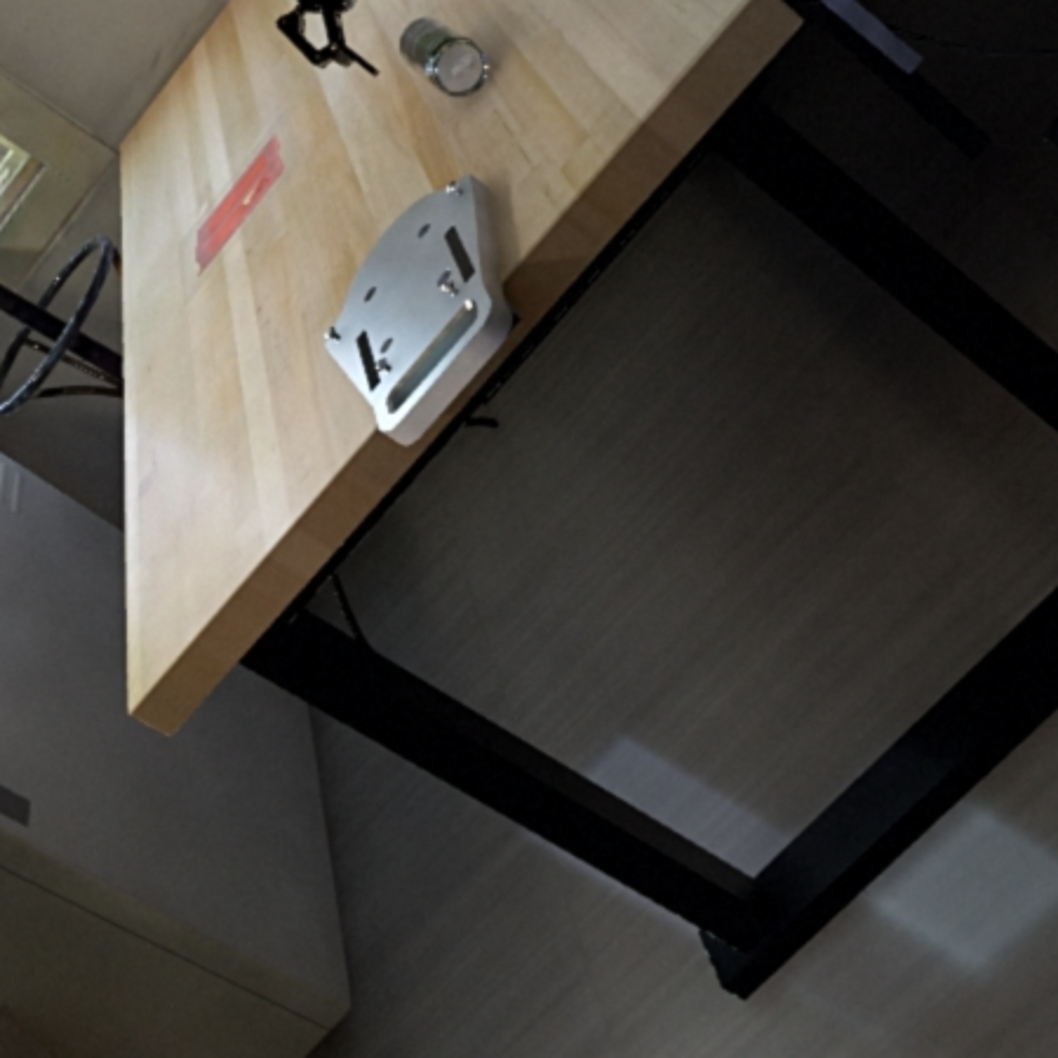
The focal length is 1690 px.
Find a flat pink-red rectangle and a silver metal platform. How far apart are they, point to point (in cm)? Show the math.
Flat pink-red rectangle: at (269, 179), depth: about 189.2 cm
Silver metal platform: at (440, 288), depth: about 127.6 cm
Gap in the image plane: about 22.7 cm
Depth gap = 189.2 - 127.6 = 61.6 cm
Total distance = sqrt(gap in the image plane^2 + depth gap^2) = sqrt(22.7^2 + 61.6^2) = 65.6 cm
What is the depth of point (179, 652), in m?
1.36
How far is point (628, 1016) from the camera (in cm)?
180.3
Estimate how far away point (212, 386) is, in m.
1.66
